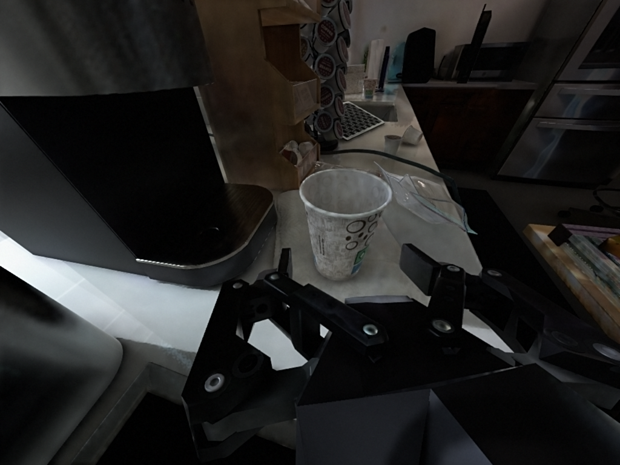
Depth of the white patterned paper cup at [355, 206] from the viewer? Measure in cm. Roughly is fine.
The estimated depth of the white patterned paper cup at [355, 206] from the camera is 25cm.
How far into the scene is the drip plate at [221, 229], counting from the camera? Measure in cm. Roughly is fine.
The estimated depth of the drip plate at [221, 229] from the camera is 28cm.
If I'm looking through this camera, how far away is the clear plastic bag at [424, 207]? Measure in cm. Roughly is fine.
From where the picture was taken, the clear plastic bag at [424, 207] is about 27cm away.
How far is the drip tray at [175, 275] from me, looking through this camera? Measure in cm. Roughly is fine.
The distance from the camera to the drip tray at [175, 275] is 24cm.
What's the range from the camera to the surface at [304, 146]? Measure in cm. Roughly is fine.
The camera depth at the surface at [304, 146] is 49cm.
